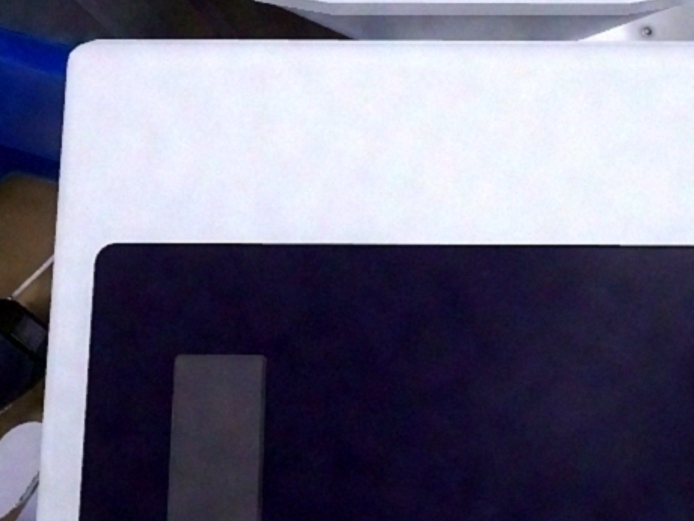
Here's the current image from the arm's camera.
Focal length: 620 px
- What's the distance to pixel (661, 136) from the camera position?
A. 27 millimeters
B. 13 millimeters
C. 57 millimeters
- C
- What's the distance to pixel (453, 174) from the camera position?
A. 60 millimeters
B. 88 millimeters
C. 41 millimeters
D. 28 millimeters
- A
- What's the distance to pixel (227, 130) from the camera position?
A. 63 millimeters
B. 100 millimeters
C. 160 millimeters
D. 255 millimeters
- A
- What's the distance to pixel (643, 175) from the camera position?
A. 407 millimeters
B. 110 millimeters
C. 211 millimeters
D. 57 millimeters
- D
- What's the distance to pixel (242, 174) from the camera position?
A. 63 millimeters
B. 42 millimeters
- A
